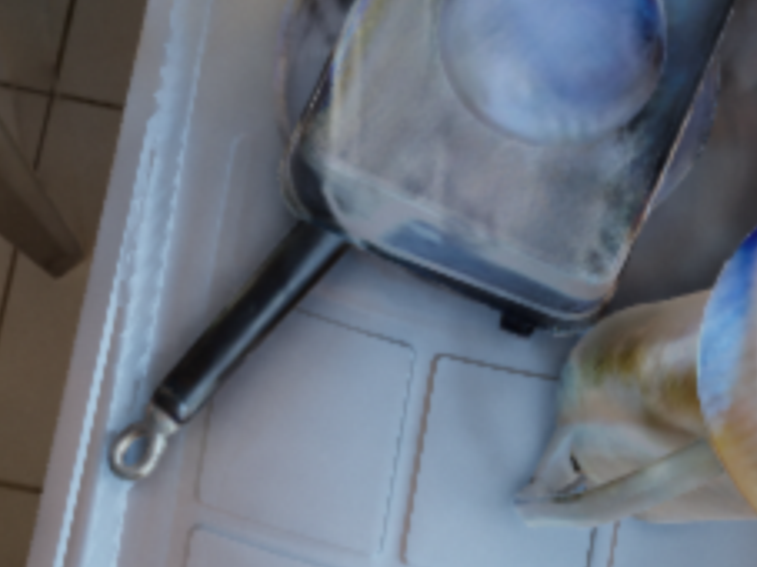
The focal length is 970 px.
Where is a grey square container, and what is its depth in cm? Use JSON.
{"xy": [508, 251], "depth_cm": 48.9}
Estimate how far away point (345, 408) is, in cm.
57.5
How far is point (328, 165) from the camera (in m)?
0.490
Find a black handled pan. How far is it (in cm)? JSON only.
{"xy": [195, 368], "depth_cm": 54.3}
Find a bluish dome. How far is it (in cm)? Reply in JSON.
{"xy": [525, 48], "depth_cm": 45.7}
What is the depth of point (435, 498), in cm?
57.2
